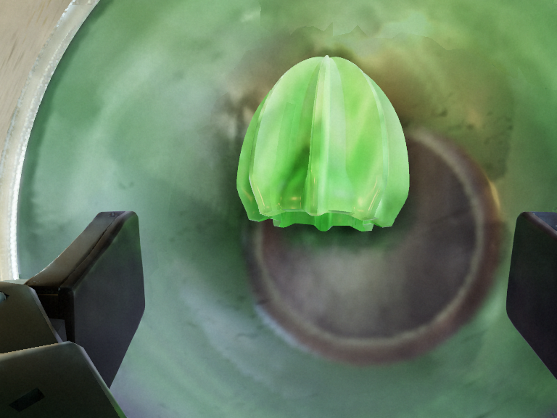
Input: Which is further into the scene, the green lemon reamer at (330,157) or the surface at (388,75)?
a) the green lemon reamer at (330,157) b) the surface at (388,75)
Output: b) the surface at (388,75)
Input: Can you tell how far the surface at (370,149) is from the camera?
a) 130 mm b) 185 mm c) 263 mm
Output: b) 185 mm
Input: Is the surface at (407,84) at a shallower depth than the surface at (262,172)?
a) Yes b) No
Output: b) No
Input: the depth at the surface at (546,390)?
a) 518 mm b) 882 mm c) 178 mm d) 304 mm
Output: c) 178 mm
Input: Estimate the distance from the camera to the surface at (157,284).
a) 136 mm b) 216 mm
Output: b) 216 mm
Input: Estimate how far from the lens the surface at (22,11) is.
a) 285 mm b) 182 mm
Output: a) 285 mm
